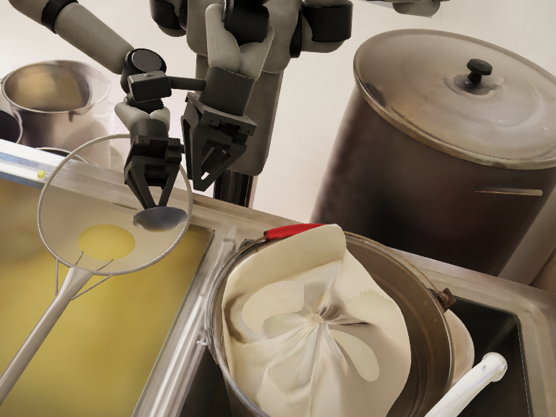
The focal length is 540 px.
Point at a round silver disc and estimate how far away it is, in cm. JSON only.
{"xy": [153, 218], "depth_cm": 73.0}
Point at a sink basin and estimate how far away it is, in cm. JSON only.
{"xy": [192, 228], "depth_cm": 96.2}
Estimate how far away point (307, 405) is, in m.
0.660
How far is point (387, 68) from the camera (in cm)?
101.8
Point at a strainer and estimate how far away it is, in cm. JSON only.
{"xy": [65, 213], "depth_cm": 93.1}
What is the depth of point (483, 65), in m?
0.993
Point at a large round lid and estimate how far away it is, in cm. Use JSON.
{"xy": [415, 79], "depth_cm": 98.6}
